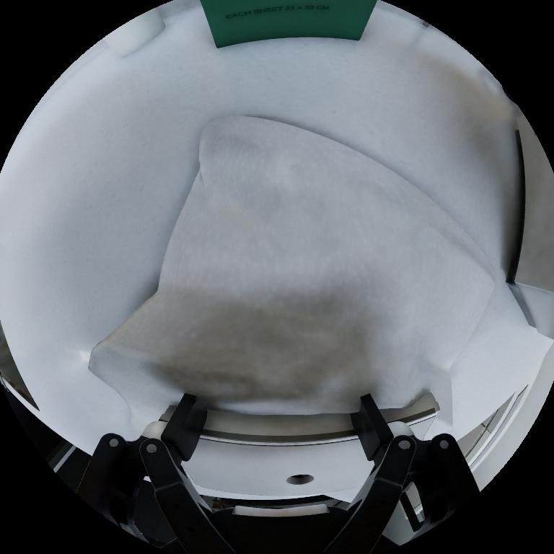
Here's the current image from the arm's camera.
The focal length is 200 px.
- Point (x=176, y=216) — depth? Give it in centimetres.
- 9.9 cm
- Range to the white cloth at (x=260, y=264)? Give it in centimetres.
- 8.0 cm
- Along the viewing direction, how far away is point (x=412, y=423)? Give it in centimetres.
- 8.2 cm
